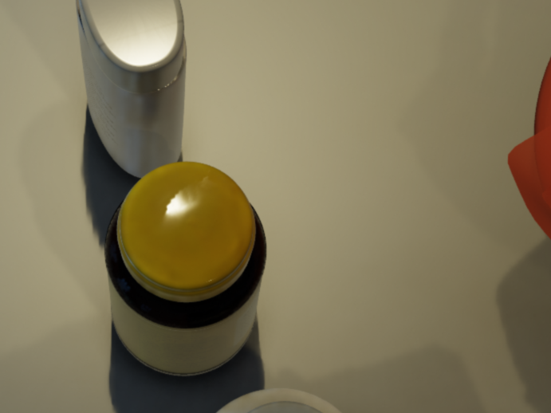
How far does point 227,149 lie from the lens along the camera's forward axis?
30.68 inches

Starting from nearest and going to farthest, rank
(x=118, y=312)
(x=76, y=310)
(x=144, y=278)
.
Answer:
(x=144, y=278) < (x=118, y=312) < (x=76, y=310)

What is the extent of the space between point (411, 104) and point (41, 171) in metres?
0.132

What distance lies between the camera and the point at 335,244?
772 mm

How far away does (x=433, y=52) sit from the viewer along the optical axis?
0.792 meters

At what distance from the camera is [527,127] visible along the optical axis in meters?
0.787

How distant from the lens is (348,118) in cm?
78.4

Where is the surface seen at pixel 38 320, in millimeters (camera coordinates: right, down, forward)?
(-81, 39, 760)

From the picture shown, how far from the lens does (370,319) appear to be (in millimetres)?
765

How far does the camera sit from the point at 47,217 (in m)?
0.770

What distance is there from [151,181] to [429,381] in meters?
0.150

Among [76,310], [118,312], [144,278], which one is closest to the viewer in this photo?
[144,278]

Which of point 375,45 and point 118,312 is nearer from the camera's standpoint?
point 118,312

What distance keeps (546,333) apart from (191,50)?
0.159 meters

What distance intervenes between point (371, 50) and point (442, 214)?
0.211ft

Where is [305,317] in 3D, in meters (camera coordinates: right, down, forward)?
(0.010, 0.038, 0.764)

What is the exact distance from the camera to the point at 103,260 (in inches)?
30.17

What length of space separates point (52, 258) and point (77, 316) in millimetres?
22

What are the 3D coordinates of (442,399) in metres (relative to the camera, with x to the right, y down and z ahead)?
(0.057, 0.065, 0.759)

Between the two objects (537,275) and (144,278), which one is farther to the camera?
(537,275)

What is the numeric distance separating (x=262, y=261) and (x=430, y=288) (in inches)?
3.99

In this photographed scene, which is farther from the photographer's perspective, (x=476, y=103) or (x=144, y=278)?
(x=476, y=103)

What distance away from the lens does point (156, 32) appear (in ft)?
2.180
